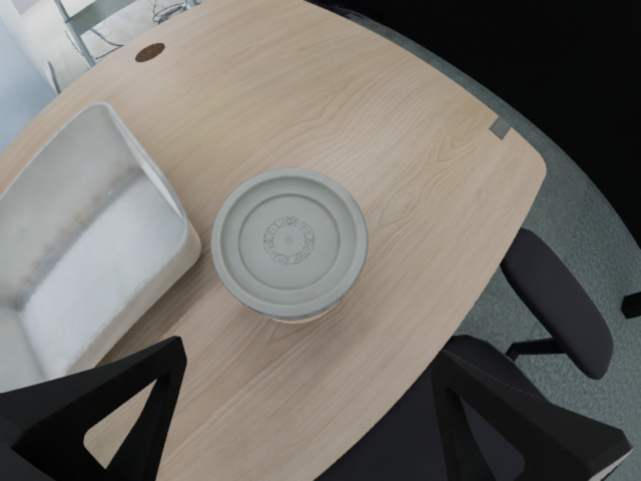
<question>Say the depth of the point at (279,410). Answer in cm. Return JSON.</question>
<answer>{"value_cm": 18.8}</answer>
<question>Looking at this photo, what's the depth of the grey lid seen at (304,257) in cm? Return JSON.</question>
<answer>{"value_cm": 14.7}</answer>
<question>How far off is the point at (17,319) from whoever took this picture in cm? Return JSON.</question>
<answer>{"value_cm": 17.7}</answer>
